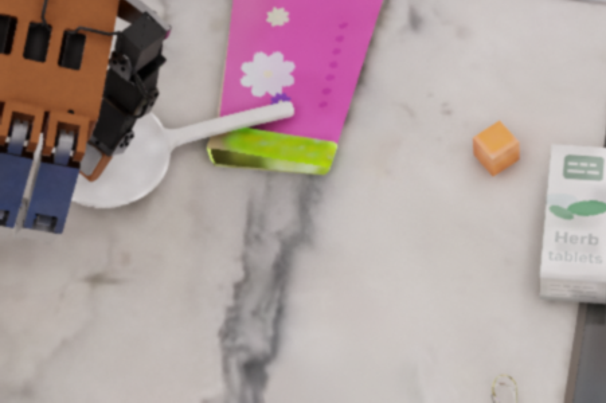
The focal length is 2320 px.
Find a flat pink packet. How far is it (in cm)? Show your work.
Location: (321, 36)
Opposite edges: (224, 61), (356, 83)
Span in pixels = sqrt((356 - 224)**2 + (83 - 61)**2) = 134 px
Physical span ~ 12.0 cm
Depth = focal length * physical span / span in pixels = 2320 * 12.0 / 134 = 207.8 cm
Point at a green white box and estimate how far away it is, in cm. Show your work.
Location: (585, 192)
Opposite edges: (572, 300), (583, 146)
Span in pixels = sqrt((583 - 572)**2 + (300 - 146)**2) = 154 px
Physical span ~ 13.4 cm
Depth = focal length * physical span / span in pixels = 2320 * 13.4 / 154 = 201.9 cm
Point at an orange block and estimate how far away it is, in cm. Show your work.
Location: (487, 149)
Opposite edges: (484, 130), (508, 166)
Span in pixels = sqrt((508 - 484)**2 + (166 - 130)**2) = 43 px
Physical span ~ 3.8 cm
Depth = focal length * physical span / span in pixels = 2320 * 3.8 / 43 = 205.0 cm
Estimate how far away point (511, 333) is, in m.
1.91
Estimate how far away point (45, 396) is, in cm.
188.4
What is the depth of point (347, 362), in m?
1.90
